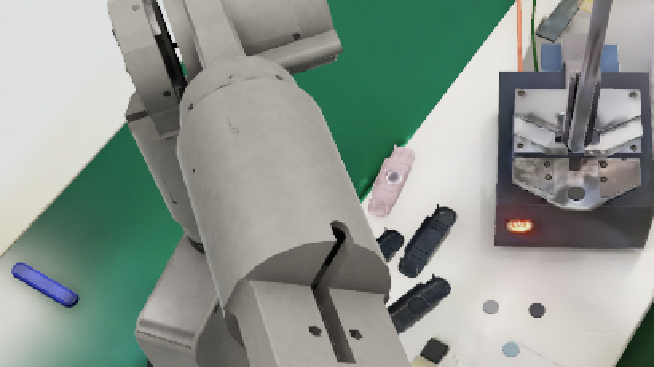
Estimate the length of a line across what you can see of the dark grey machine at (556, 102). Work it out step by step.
Physical size ≈ 14.9 cm
Opposite edges: (497, 101), (650, 105)
Apparent size = sqrt((650 - 497)^2 + (105 - 101)^2) = 153 px
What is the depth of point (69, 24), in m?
1.217
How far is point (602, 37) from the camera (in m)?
0.839
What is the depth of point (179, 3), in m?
0.513
